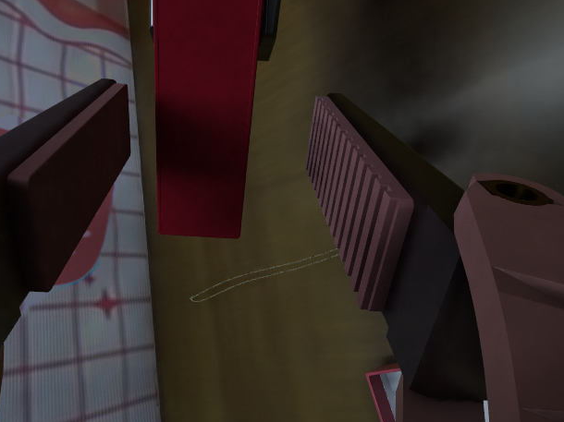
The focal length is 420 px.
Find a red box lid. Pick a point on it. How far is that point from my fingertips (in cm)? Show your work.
Where the fingertips would meet: pixel (220, 124), depth: about 11.0 cm
Red box lid: pixel (192, 44), depth: about 9.7 cm
Ahead = object depth - fingertip depth = 9.7 - 11.0 = -1.3 cm
Right of the fingertips: about -0.6 cm
Down from the fingertips: about -1.6 cm
Total distance = sqrt(ahead^2 + right^2 + down^2) = sqrt((-1.3)^2 + (-0.6)^2 + (-1.6)^2) = 2.1 cm
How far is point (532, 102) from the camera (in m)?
0.196
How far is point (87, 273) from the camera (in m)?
0.340
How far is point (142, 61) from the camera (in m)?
0.435
